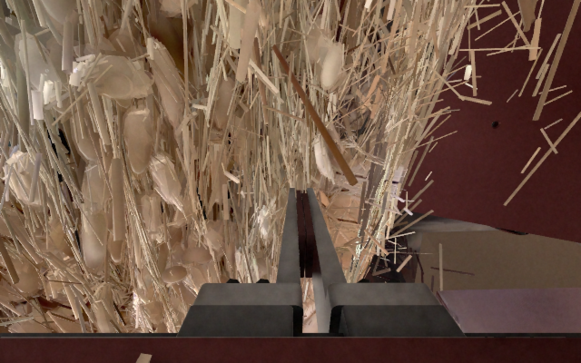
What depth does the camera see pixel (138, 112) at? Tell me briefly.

Pixel (138, 112) sits 10.5 cm from the camera.

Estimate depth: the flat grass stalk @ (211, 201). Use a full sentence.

Seen from the camera, the flat grass stalk @ (211, 201) lies at a depth of 14.3 cm.

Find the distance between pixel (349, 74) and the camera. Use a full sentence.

From where the picture was taken, pixel (349, 74) is about 10.9 cm away.

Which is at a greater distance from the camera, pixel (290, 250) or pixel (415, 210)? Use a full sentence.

Between pixel (290, 250) and pixel (415, 210), the greater distance from the camera belongs to pixel (415, 210).

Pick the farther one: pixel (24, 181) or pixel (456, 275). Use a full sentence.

In terms of distance to the camera, between pixel (24, 181) and pixel (456, 275) the larger belongs to pixel (456, 275).

